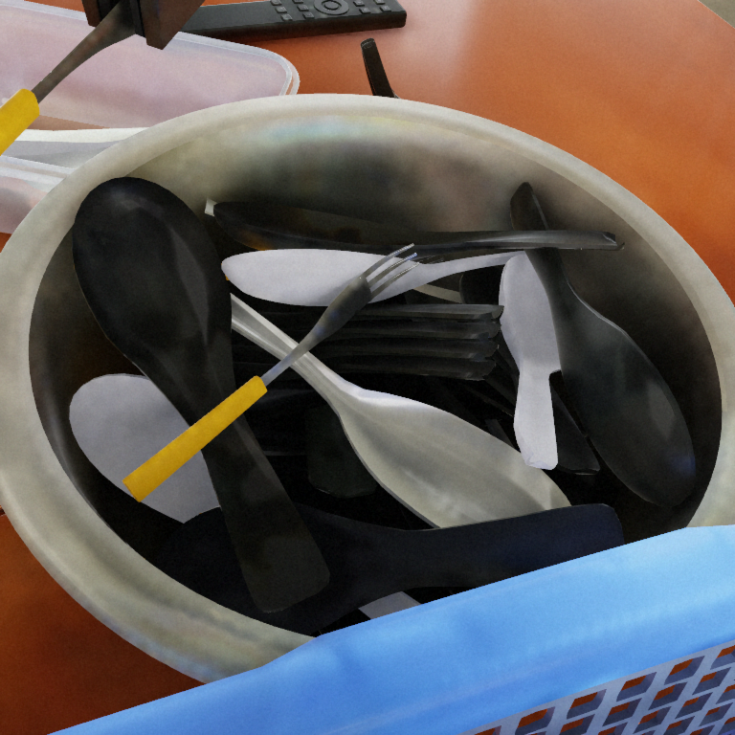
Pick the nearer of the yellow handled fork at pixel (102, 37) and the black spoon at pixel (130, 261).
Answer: yellow handled fork
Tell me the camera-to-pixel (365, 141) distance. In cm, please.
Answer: 36.4
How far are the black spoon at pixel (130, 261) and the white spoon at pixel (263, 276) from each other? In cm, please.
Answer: 5.3
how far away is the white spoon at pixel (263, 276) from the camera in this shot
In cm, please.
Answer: 27.6
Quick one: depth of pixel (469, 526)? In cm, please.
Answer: 24.6
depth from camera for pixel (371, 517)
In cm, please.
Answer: 29.8
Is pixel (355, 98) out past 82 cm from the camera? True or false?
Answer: false
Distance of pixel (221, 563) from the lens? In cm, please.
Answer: 29.2
